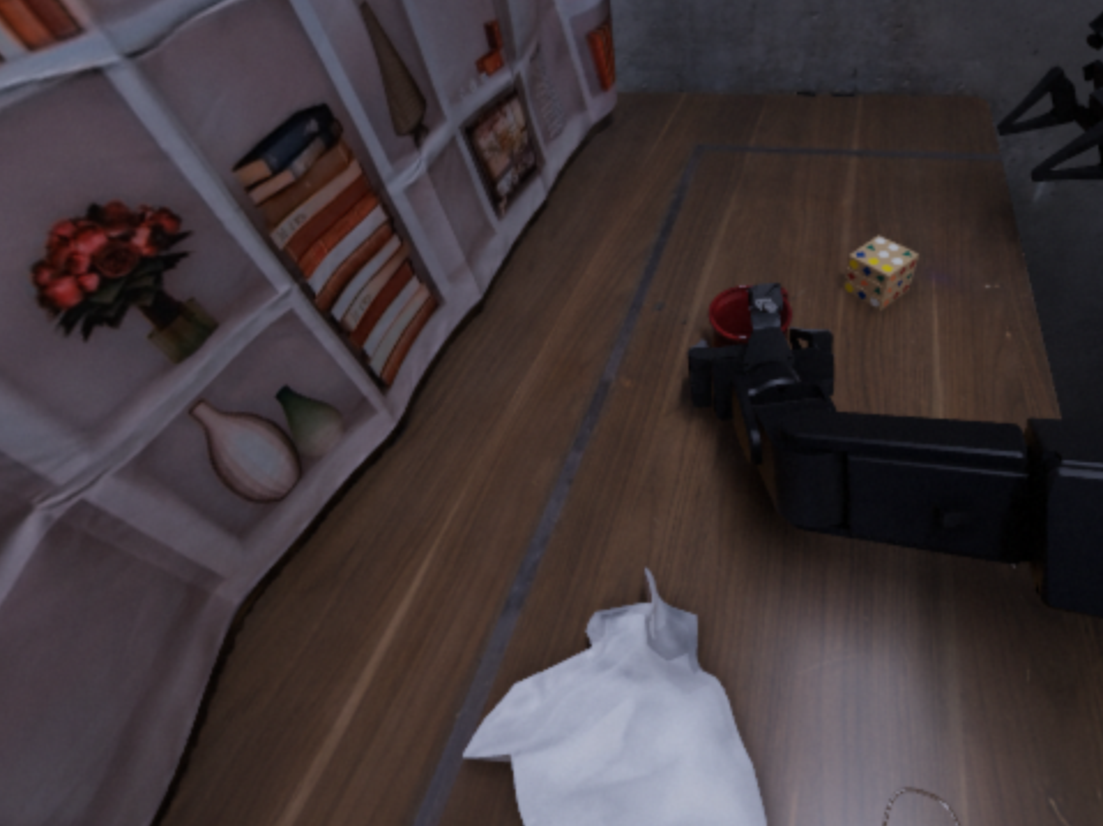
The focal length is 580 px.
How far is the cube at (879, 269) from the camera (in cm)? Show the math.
Real size ≈ 8.2 cm
Opposite edges: (863, 303), (894, 241)
Size in the image = √((894 − 863)² + (303 − 241)²) = 69 px
Depth = focal length × real size ÷ size in the image = 580 × 8.2 ÷ 69 = 68.9 cm
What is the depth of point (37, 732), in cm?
34.6
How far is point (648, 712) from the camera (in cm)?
40.4
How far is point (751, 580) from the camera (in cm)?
50.0
